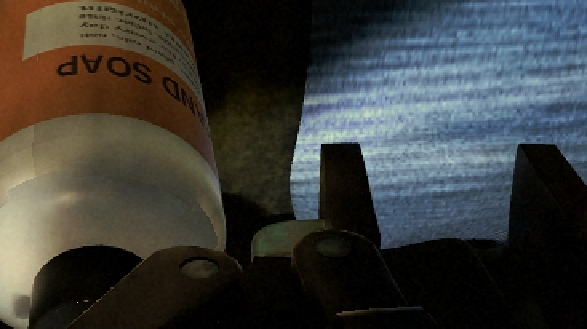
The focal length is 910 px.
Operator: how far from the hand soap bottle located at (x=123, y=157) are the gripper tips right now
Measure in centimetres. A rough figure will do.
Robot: 7 centimetres.
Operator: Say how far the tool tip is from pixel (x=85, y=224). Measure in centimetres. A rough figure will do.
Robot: 8 centimetres.
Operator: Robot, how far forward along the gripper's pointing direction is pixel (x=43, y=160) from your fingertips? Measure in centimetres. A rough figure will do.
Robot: 3 centimetres.
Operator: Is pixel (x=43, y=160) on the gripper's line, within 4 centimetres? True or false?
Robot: False.
